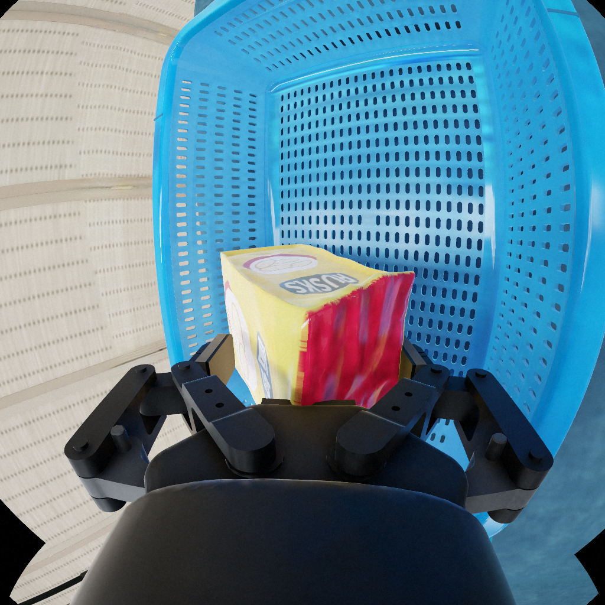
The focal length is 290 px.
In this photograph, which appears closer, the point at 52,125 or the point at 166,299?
the point at 166,299

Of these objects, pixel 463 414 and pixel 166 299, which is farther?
pixel 166 299

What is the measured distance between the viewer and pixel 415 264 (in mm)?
190

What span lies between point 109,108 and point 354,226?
79.3 cm

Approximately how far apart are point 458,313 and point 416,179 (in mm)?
98

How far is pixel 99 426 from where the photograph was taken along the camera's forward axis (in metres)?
0.066

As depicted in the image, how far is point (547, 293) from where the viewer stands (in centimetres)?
8.6

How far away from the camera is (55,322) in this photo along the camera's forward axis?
0.547 metres

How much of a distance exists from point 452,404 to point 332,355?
5.5 cm

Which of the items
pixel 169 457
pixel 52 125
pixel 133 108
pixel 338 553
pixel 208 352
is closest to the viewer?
pixel 338 553

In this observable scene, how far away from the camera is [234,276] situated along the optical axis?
0.150 meters

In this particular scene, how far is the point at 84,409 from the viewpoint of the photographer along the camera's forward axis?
24.17 inches

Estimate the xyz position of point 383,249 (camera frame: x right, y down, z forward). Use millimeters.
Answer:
(59, -39, 202)

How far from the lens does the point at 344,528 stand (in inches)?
0.89

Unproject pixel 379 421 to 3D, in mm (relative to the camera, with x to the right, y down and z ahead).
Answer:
(19, 30, 65)

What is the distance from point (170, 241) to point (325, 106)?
0.165 meters

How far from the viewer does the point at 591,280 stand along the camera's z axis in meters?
0.058

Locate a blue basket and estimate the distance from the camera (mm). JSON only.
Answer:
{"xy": [579, 319], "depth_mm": 63}
